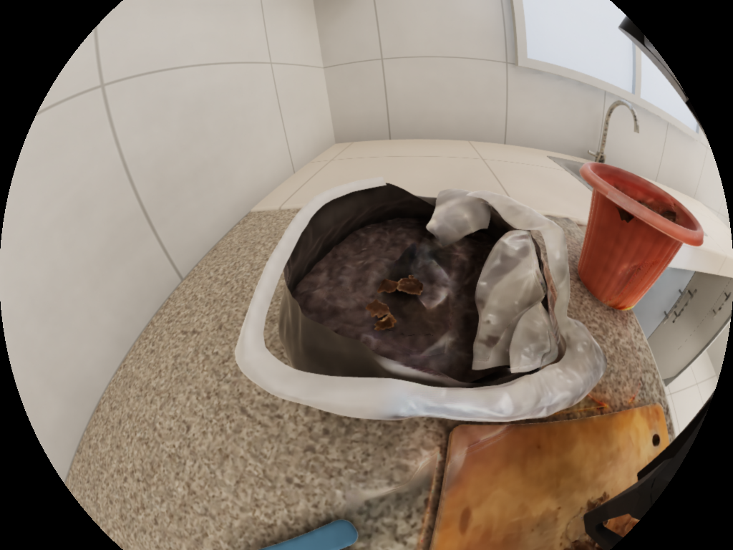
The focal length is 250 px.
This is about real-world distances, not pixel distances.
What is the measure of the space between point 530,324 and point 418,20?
3.189 ft

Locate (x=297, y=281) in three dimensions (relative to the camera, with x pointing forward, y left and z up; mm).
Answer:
(232, 65, -6)

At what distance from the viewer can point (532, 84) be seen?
572mm

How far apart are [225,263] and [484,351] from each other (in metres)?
0.360

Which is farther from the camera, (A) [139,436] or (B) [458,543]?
(A) [139,436]

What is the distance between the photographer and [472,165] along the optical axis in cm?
55.6

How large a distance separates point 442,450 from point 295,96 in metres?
0.803

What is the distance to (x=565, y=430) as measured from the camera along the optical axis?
0.379 ft

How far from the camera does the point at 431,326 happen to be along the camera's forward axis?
0.179m

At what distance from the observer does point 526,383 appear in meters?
0.075

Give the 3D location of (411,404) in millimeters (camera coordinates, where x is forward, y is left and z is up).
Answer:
(78, -16, -44)

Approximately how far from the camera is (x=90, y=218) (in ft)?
0.532

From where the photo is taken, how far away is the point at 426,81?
67.9cm

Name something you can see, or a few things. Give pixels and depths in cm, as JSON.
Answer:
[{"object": "terracotta plastic flowerpot", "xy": [616, 230], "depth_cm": 15.5}]

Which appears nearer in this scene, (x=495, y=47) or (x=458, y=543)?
(x=458, y=543)

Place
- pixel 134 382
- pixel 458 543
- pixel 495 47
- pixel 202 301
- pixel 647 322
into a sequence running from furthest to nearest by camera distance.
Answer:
1. pixel 495 47
2. pixel 647 322
3. pixel 202 301
4. pixel 134 382
5. pixel 458 543

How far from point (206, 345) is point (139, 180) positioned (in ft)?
0.792

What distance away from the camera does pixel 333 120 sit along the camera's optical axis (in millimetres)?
842
